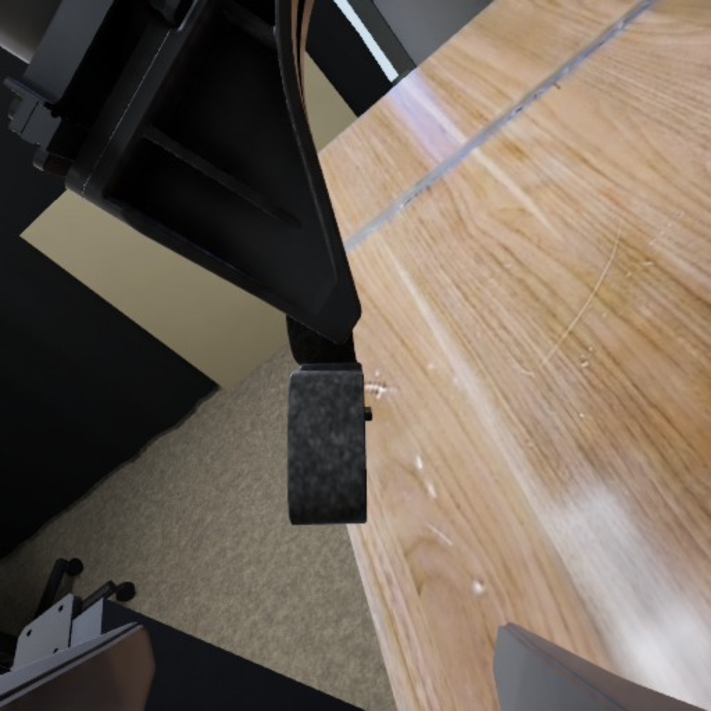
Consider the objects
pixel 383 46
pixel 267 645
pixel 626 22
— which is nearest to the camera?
pixel 626 22

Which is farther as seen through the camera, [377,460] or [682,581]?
[377,460]

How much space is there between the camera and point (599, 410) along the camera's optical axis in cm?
36.1

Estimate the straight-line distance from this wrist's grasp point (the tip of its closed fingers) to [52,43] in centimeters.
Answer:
14.8

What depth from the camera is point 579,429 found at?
1.185ft

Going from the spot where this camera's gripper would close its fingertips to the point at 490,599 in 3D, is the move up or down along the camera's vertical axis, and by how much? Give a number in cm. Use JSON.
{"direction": "down", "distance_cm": 7.1}

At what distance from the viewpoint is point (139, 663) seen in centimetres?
11.1

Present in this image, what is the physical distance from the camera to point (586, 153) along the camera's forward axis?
19.31 inches

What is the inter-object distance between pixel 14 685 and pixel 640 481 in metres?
0.304

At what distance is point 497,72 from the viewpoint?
2.099 feet

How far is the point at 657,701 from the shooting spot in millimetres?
70

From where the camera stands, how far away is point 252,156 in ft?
0.626

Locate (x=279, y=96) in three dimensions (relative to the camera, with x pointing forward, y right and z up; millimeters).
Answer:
(189, -21, 72)

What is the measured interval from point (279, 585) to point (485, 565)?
4.664 feet

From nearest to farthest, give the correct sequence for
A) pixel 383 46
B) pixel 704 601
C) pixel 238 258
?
pixel 238 258 < pixel 704 601 < pixel 383 46

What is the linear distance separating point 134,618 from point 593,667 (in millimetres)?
550

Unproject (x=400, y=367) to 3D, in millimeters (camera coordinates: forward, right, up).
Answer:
(481, 32, -8)

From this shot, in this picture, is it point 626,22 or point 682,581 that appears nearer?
point 682,581

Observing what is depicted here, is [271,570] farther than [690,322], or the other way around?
[271,570]

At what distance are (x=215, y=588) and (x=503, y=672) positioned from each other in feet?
6.018

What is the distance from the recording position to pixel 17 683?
3.01 inches

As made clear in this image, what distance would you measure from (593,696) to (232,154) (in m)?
0.162

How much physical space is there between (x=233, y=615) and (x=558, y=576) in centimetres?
154.5

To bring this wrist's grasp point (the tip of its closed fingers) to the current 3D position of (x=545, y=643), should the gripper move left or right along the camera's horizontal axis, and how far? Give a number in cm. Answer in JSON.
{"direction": "right", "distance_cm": 3.3}

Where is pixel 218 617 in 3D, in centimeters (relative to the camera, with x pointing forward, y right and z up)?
(173.8, -35.1, -67.2)

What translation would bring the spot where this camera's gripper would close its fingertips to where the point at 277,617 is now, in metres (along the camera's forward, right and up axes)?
(1.499, -0.182, -0.575)

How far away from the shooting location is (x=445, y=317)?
0.482 meters
